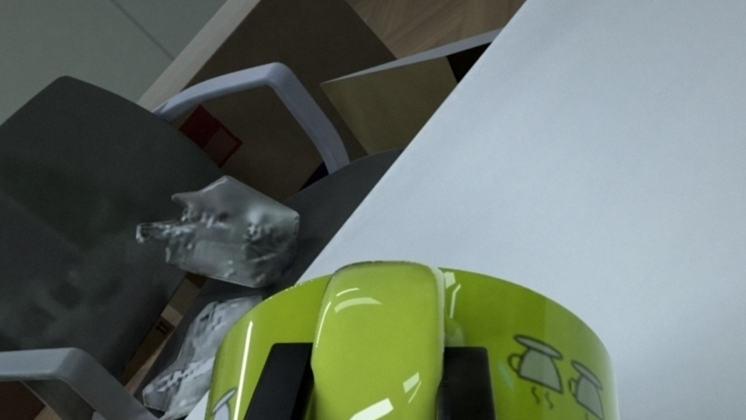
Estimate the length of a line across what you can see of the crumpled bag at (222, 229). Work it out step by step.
Physical size ≈ 14.8 cm
Edges: (198, 274), (246, 185)
Apparent size = √((246 − 198)² + (274 − 185)²) = 101 px
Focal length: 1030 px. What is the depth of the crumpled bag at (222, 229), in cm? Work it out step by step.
Distance from the camera = focal length × physical size ÷ apparent size = 1030 × 14.8 ÷ 101 = 150.9 cm
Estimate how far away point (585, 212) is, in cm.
37.8
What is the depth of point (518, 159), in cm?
44.8
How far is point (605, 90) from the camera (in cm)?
43.2
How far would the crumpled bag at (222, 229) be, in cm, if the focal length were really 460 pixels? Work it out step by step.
Distance from the camera = focal length × physical size ÷ apparent size = 460 × 14.8 ÷ 101 = 67.4 cm
